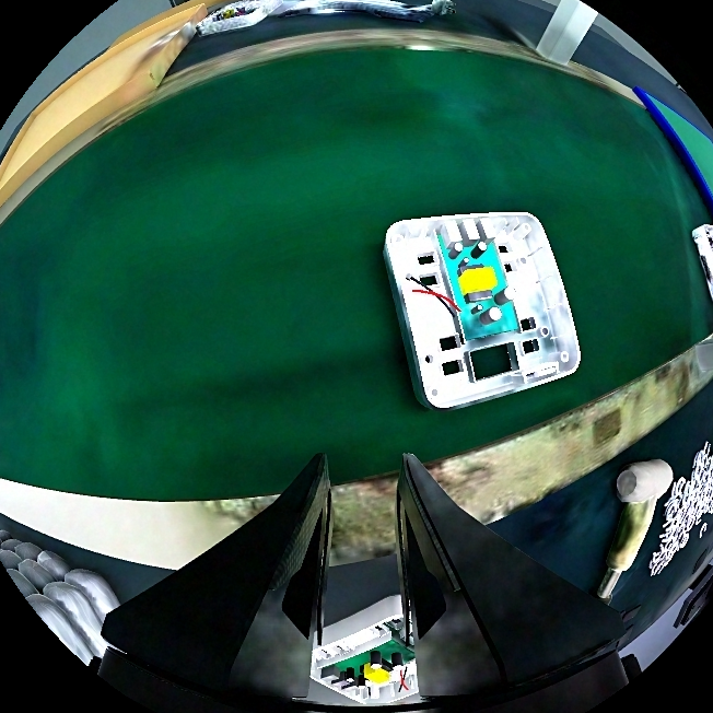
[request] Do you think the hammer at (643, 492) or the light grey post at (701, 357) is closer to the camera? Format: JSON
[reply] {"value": "hammer"}
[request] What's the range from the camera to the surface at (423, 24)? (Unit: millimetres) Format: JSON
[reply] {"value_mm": 185}
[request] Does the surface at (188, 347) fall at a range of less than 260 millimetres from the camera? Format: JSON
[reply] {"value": true}
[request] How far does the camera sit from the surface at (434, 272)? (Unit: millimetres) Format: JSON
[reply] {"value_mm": 153}
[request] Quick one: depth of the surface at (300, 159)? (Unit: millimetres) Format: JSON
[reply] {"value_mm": 167}
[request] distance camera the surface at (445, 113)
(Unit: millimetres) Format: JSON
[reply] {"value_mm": 170}
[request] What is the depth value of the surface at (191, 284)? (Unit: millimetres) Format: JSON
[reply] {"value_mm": 160}
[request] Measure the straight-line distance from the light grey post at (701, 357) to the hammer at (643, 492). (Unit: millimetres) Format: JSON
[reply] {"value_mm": 170}
